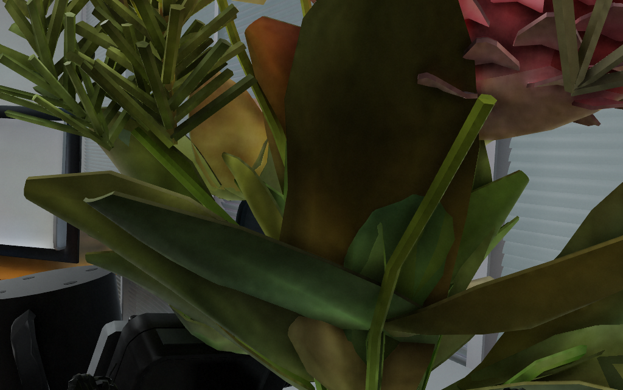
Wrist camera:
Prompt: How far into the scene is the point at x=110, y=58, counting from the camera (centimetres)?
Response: 9.8

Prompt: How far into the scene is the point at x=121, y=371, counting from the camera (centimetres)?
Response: 13.1

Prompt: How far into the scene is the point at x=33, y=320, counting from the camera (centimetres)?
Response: 18.7

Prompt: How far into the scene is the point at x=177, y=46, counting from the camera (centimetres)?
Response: 9.0

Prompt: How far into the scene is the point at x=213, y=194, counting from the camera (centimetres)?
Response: 15.2

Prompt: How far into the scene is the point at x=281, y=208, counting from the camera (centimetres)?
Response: 11.1

